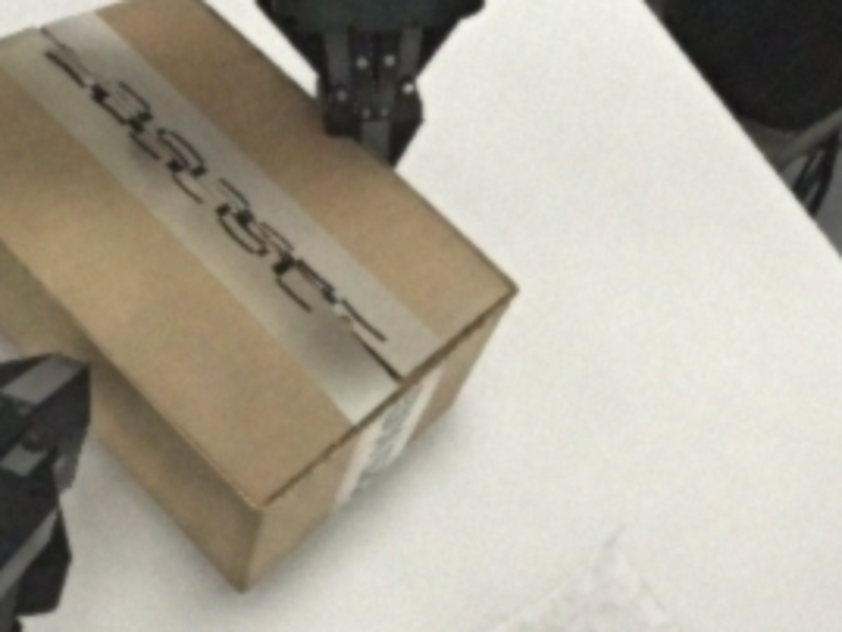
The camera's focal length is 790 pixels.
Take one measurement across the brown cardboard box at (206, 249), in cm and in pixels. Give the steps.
Actual span ≈ 23.2 cm
Opposite edges: (10, 34), (394, 457)
Span in pixels = √((394 − 10)² + (457 − 34)²) = 571 px
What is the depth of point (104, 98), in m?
0.320
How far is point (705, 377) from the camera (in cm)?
47.1
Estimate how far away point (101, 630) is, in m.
0.310
